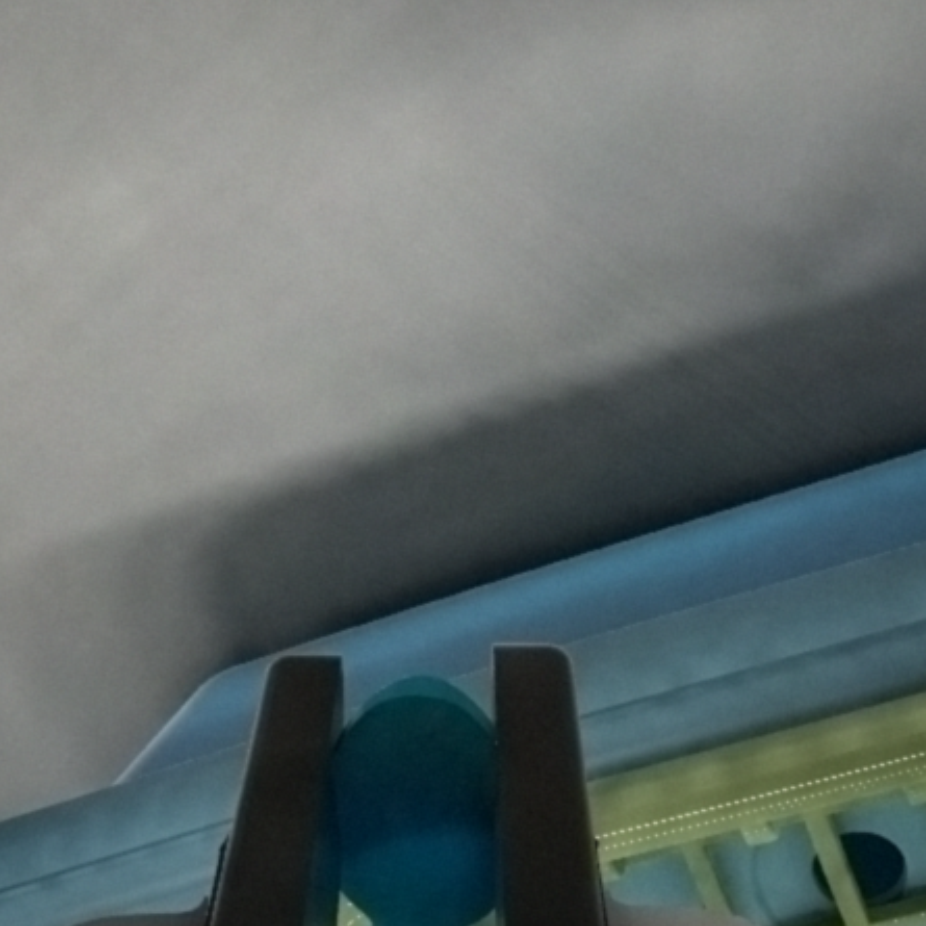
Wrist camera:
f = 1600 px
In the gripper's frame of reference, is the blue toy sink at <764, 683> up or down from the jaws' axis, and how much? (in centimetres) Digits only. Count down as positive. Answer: 5.4
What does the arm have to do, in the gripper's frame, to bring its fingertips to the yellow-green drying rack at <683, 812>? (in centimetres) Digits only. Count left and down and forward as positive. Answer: (-3.5, 7.0, 7.2)
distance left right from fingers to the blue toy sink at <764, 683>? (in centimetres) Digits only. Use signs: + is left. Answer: -4.7
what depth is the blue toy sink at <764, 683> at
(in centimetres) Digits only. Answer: 23.3
